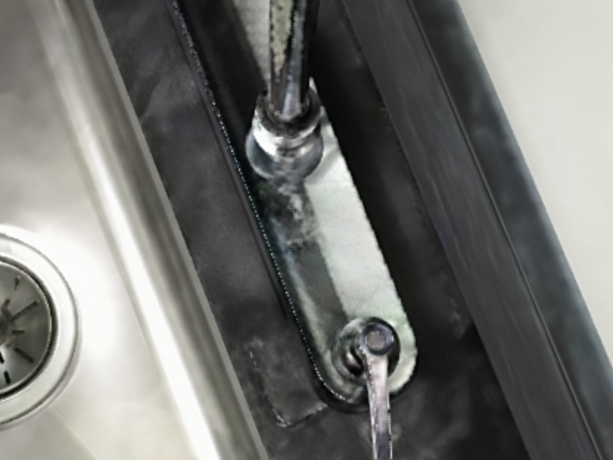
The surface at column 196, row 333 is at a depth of 651 millimeters.
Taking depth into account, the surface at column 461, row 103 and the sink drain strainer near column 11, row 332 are 361 millimeters apart.
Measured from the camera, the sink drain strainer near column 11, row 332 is 686 millimeters away.
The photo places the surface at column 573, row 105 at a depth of 372 millimeters.
